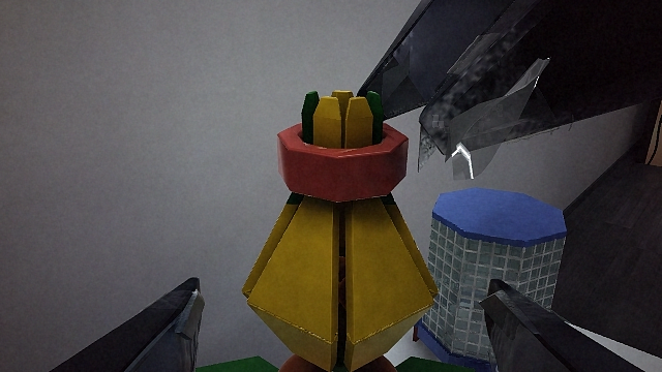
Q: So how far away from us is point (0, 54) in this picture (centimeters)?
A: Its depth is about 38.6 cm.
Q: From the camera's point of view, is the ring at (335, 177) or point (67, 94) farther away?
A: Farther: point (67, 94)
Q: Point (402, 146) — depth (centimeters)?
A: Around 9.7 cm.
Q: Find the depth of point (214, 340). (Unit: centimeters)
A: Maybe 64.8 cm.
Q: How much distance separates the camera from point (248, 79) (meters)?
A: Approximately 0.584 m.
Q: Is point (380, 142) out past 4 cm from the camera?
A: yes
